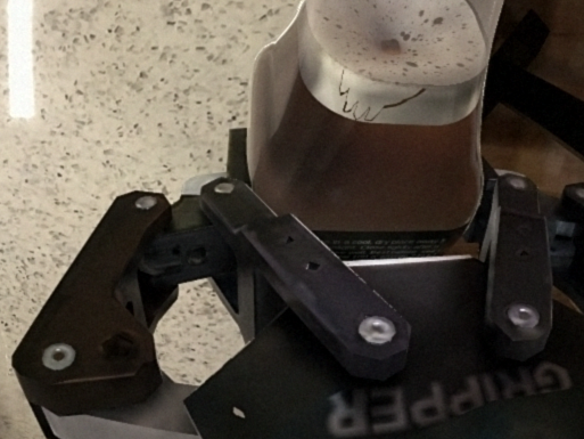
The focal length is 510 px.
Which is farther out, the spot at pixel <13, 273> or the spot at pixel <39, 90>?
spot at pixel <13, 273>
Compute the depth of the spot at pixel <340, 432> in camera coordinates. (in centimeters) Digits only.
7.0
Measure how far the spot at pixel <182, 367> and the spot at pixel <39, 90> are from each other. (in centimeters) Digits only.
19.7
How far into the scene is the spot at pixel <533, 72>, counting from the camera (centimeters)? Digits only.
114.8
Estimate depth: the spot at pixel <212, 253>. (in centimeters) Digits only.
12.1
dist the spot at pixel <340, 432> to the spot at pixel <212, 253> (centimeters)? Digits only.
6.2
